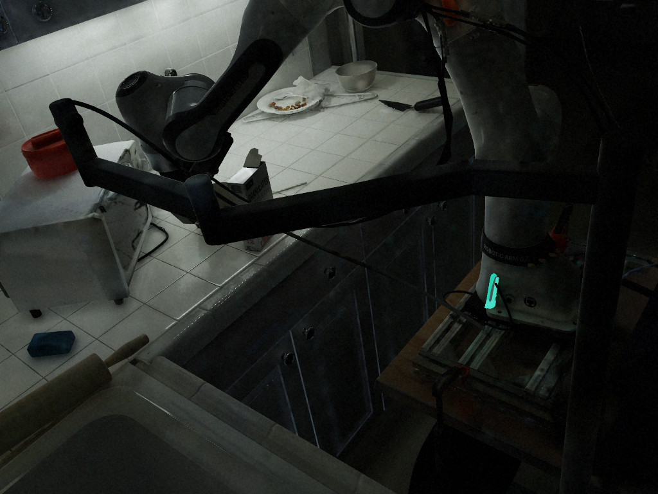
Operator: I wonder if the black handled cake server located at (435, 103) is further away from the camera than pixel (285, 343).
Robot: Yes
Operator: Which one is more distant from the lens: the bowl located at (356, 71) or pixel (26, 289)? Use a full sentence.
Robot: Between pixel (26, 289) and the bowl located at (356, 71), the one that lies farther from the camera is the bowl located at (356, 71).
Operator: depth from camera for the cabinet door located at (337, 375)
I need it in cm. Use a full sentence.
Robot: The range from the camera to the cabinet door located at (337, 375) is 155 centimetres.
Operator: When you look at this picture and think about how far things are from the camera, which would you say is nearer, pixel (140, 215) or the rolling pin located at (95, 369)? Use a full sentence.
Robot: Depth-wise, of pixel (140, 215) and the rolling pin located at (95, 369), the nearer is the rolling pin located at (95, 369).
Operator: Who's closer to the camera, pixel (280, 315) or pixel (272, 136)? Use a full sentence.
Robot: Looking at pixel (280, 315) and pixel (272, 136), what sits nearer the lens is pixel (280, 315).
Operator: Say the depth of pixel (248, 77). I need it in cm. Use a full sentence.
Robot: The depth of pixel (248, 77) is 93 centimetres.
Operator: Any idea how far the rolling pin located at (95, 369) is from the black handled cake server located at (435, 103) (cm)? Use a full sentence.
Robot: The vector from the rolling pin located at (95, 369) to the black handled cake server located at (435, 103) has a length of 115 centimetres.
